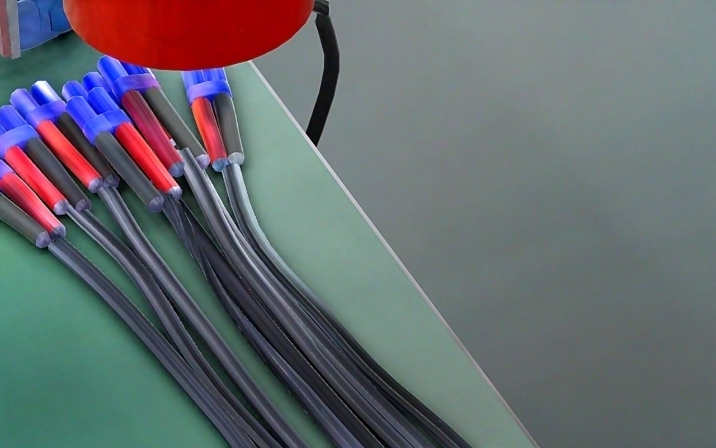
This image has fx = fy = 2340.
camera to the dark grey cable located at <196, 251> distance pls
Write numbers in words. eighty-six centimetres
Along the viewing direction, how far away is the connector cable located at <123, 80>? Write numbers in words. ninety-two centimetres
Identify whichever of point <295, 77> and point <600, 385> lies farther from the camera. point <295, 77>
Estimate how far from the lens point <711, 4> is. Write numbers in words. two hundred twenty-five centimetres
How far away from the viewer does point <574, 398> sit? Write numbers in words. one hundred eighty-six centimetres
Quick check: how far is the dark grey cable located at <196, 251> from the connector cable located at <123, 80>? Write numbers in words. ten centimetres
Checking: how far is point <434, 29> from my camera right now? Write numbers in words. two hundred twenty-two centimetres
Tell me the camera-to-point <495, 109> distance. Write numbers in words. two hundred thirteen centimetres
